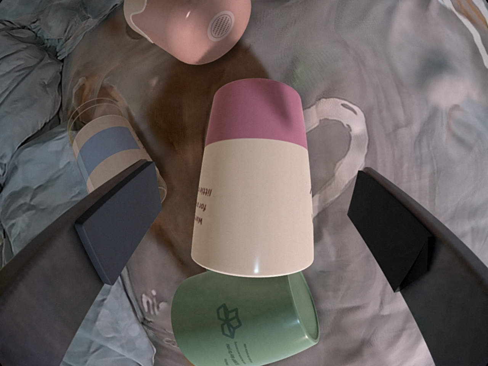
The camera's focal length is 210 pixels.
### What distance is point 39,199 from the robot's fingertips?
34.3 cm away.

### Operator question: is point 194,22 to the gripper's left in this view? Return a boolean.
true

### Tell me which way, left or right, the TCP should go for point 193,12.
Left, judging by the image.

